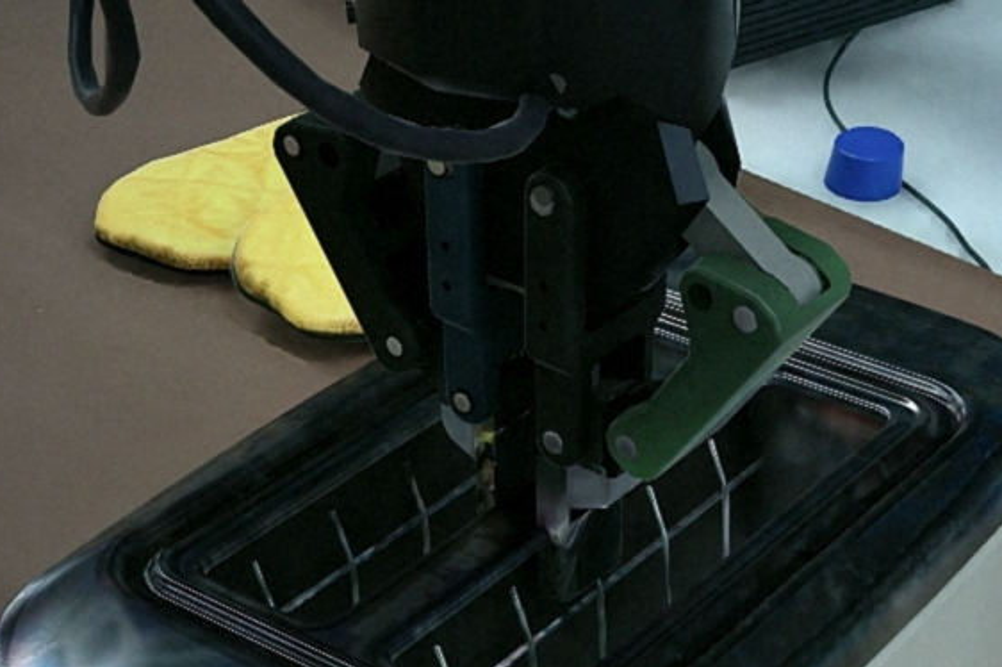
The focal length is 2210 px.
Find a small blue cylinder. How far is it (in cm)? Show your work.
Location: (863, 154)
Opposite edges: (827, 164), (903, 164)
Apparent size = 903 - 827 = 76 px
True size: about 3.7 cm
Distance = focal length * true size / apparent size = 2210 * 3.7 / 76 = 107.6 cm
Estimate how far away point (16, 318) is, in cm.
93.4
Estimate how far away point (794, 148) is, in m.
1.114
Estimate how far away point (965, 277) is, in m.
0.986
